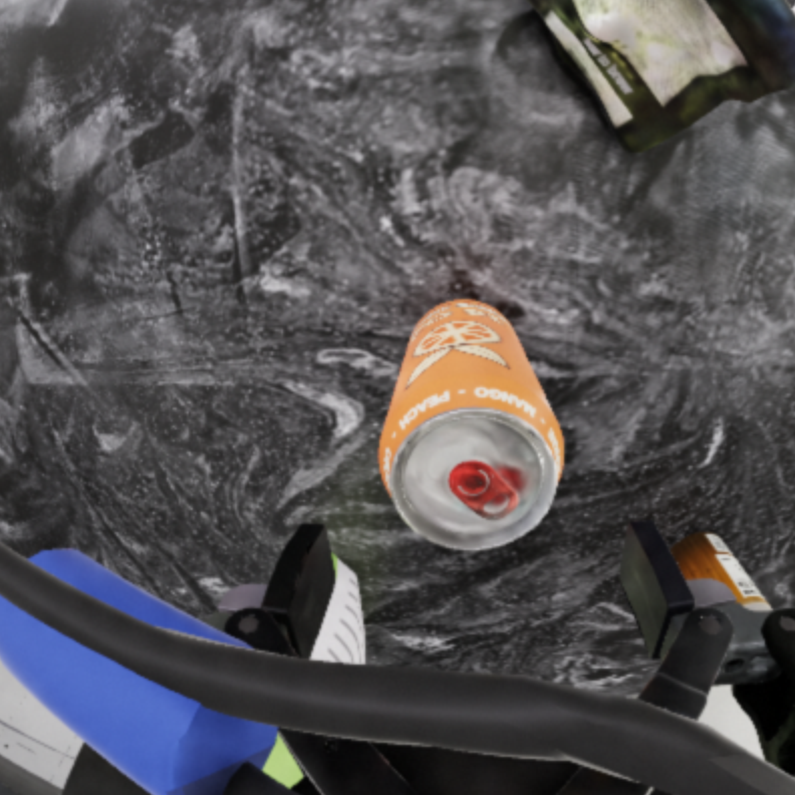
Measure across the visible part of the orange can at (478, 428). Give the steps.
True span: about 6.1 cm
Edges: (391, 403), (563, 454)
Span in pixels = sqrt((563 - 391)^2 + (454 - 403)^2) = 179 px
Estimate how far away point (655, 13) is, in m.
0.188
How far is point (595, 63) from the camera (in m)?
0.234
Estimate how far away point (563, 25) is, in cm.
23.0
